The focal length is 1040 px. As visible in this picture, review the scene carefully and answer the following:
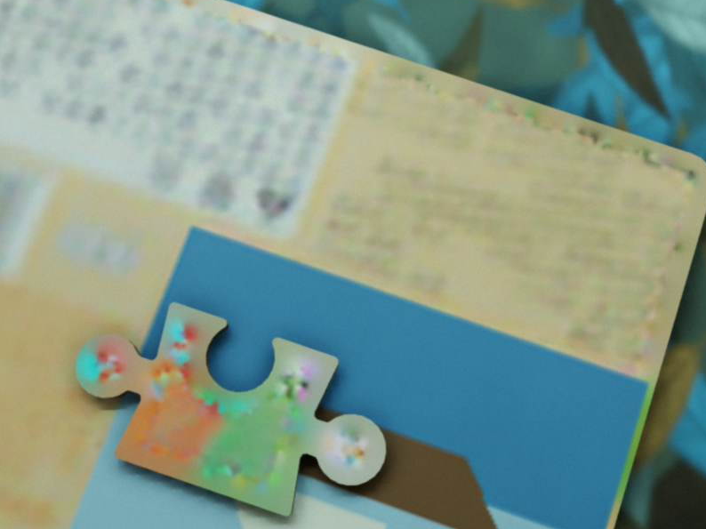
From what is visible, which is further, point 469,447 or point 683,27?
point 683,27

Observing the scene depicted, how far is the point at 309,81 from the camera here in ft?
0.61

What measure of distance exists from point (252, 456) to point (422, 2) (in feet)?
0.29

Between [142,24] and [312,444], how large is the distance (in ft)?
0.27

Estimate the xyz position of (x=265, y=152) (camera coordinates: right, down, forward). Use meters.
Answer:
(-0.015, -0.020, 0.182)

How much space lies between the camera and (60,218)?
0.18m

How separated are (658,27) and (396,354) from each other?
79mm

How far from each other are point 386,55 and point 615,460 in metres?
0.08

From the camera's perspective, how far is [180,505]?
170mm

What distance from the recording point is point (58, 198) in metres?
0.18

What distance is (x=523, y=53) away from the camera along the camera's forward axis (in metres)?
0.19

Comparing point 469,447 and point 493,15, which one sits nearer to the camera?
point 469,447

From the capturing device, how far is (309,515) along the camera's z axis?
16.9 cm

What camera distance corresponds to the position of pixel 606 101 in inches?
7.43

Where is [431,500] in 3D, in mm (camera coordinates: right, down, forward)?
(13, 38, 169)

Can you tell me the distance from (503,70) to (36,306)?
0.303ft

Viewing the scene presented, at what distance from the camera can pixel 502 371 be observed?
6.82 inches

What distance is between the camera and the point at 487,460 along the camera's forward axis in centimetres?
17.0

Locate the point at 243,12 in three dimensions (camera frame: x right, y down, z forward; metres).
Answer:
(-0.020, -0.045, 0.188)

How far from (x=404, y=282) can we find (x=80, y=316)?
5.5 cm
